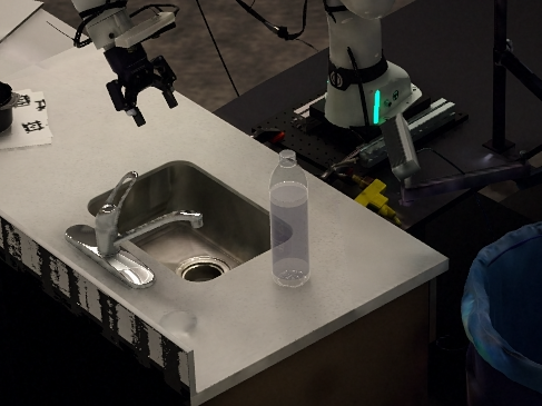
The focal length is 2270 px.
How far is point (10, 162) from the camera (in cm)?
470.2
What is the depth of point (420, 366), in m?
4.466
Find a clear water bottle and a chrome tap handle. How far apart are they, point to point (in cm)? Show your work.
Clear water bottle: pixel (289, 237), depth ≈ 421.8 cm
Chrome tap handle: pixel (110, 225), depth ≈ 434.5 cm
Difference across the image ≈ 33.9 cm
Depth difference = 434.5 − 421.8 = 12.7 cm
Distance = √(difference across the image² + depth difference²) = √(33.9² + 12.7²) = 36.2 cm
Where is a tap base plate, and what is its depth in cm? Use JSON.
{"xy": [124, 268], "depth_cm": 434.9}
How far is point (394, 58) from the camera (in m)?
5.235
